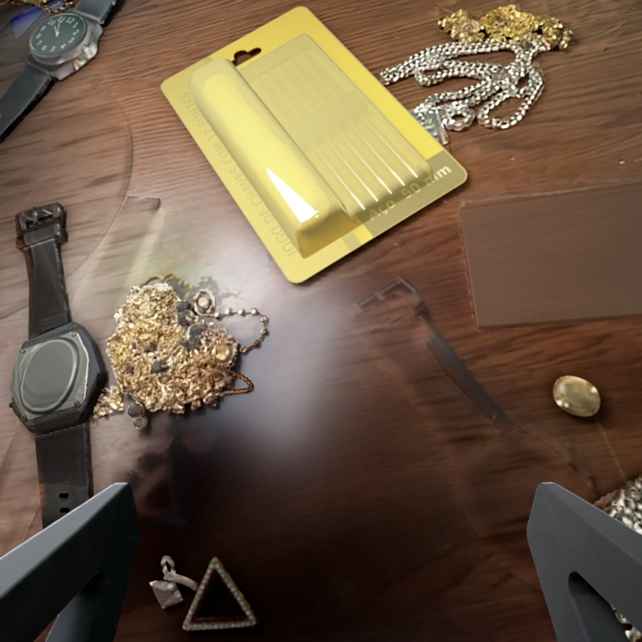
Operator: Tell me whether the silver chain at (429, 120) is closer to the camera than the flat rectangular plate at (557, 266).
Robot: no
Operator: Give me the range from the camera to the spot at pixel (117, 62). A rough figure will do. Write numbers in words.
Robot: ten inches
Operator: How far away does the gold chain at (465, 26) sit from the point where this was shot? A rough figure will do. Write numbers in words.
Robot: eight inches
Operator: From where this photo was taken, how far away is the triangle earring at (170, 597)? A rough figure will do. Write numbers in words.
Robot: six inches
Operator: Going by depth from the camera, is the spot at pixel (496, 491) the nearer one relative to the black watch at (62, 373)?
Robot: yes
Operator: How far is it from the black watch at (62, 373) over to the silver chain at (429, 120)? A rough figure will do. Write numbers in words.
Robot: seven inches
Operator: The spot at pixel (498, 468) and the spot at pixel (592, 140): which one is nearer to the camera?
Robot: the spot at pixel (498, 468)
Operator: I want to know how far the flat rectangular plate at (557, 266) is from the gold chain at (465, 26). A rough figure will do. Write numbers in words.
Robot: five inches
